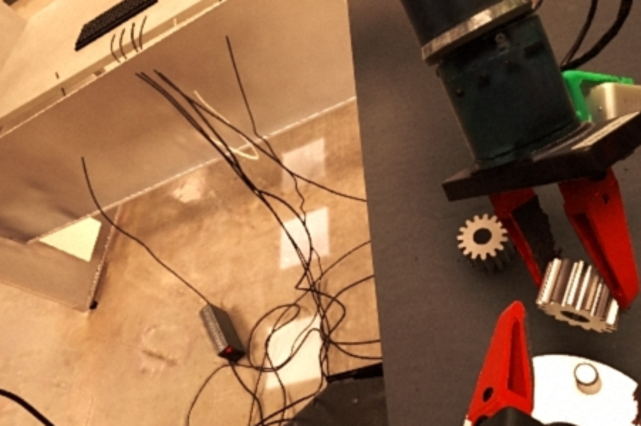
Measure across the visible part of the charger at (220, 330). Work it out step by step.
Actual size ≈ 22.7 cm
Endpoints: (208, 303), (235, 363)
Apparent size = √((235 - 208)² + (363 - 303)²) = 66 px
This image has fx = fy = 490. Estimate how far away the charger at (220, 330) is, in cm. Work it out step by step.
Depth = focal length · actual size / apparent size = 490 · 22.7 / 66 = 168.5 cm
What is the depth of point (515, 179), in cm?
24.7
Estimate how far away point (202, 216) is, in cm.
210.9
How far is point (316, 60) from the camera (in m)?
1.259
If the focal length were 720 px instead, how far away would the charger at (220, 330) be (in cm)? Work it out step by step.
Depth = focal length · actual size / apparent size = 720 · 22.7 / 66 = 247.6 cm
